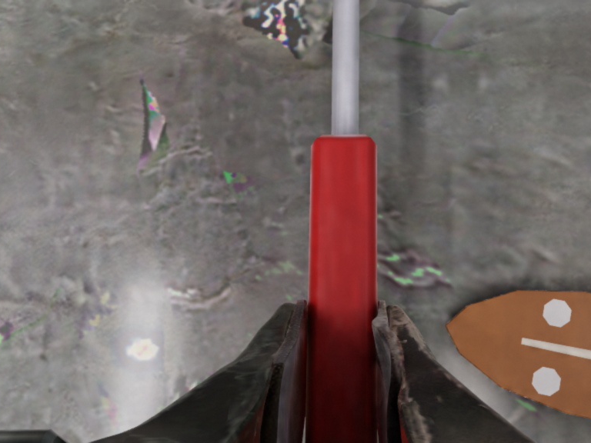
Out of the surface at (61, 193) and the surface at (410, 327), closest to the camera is the surface at (410, 327).
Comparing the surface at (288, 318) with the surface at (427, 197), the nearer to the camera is the surface at (288, 318).
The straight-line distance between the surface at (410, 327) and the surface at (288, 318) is 0.9 inches.
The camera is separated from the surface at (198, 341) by 7.7 inches.
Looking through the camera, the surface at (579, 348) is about 7.0 inches away.
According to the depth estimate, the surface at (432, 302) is 7.4 inches from the camera.
